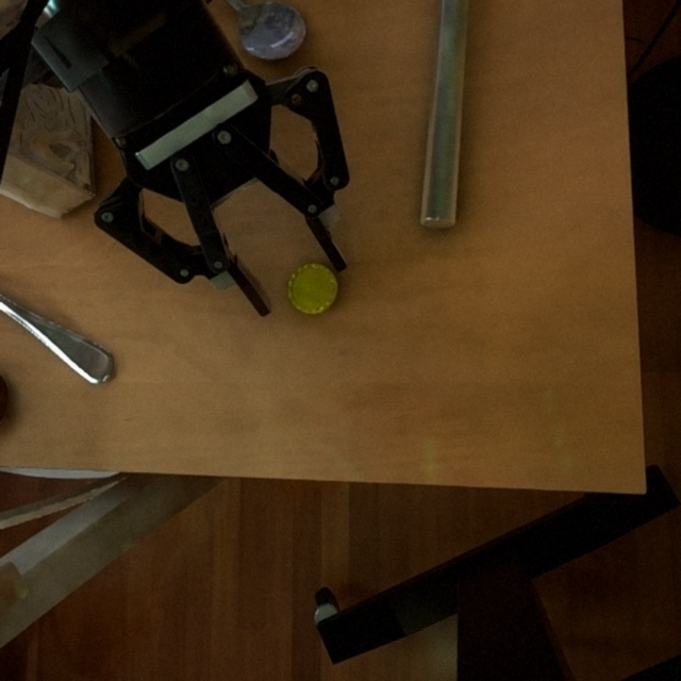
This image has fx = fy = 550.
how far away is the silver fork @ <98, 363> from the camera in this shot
Depth: 38.4 cm.
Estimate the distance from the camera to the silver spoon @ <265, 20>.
It's roughly 38.6 cm from the lens.
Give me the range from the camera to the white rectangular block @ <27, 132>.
The white rectangular block @ <27, 132> sits about 34.1 cm away.
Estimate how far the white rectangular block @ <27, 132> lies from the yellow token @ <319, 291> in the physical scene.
Around 20.6 cm, point to point.
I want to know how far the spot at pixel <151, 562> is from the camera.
Depth: 115.2 cm.
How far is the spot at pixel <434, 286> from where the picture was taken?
34.3 cm or so.
